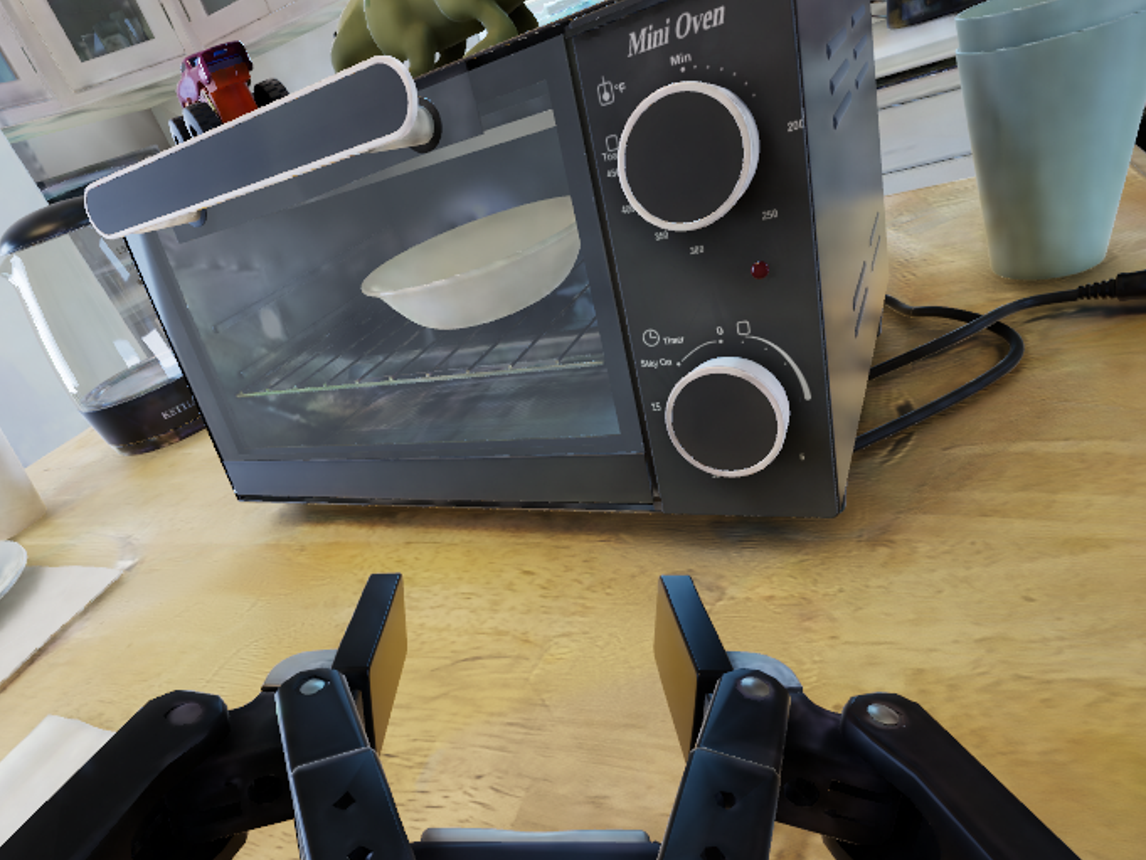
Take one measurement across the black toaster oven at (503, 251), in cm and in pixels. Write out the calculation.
Real size ≈ 38.7 cm
Endpoints: (128, 251), (886, 251)
Size in the image = 886 − 128 = 758 px
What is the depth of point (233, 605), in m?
0.391
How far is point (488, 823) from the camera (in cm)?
22.7
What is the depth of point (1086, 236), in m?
0.389
